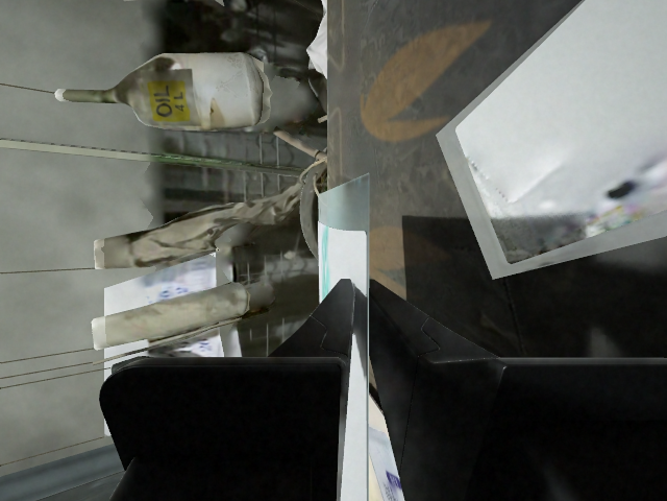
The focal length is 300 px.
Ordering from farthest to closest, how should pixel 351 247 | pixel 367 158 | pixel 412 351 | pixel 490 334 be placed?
pixel 367 158 → pixel 490 334 → pixel 351 247 → pixel 412 351

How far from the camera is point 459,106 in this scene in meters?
0.175

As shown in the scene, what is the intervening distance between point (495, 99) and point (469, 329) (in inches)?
5.37

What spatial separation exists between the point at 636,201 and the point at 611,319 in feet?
0.168

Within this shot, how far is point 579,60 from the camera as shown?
0.118 meters

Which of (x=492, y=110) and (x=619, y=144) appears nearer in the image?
(x=619, y=144)

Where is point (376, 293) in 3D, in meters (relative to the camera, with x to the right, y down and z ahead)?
(0.013, 0.013, 0.091)

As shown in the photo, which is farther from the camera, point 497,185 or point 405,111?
point 405,111

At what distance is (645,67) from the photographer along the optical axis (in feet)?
0.336

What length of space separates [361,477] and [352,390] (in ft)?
0.090

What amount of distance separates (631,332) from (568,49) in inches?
4.63

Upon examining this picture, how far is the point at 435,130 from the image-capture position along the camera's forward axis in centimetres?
19.4

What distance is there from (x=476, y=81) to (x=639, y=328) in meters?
0.138

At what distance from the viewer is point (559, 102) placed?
12.6cm

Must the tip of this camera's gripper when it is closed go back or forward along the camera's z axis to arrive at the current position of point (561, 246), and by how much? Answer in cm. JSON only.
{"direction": "forward", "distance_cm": 2.5}

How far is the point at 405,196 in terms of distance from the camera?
0.230 meters

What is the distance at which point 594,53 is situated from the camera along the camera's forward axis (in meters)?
0.113

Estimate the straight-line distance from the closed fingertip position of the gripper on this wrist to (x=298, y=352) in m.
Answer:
0.054

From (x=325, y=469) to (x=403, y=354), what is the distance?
3.1 centimetres

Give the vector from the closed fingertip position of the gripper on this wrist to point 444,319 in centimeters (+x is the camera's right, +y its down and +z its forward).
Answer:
(7.3, 3.5, 10.6)

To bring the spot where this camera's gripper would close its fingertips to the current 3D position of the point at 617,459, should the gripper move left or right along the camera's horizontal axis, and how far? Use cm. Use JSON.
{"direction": "right", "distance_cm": 2.5}

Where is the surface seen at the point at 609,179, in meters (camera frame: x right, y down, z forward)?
(0.107, -0.028, 0.116)

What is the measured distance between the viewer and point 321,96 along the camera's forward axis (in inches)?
37.38

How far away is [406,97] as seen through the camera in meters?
0.211

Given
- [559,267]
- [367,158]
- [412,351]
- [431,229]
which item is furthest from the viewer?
[367,158]

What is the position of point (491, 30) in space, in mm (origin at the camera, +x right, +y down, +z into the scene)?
(80, -111, 151)

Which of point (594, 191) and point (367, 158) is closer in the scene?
point (594, 191)
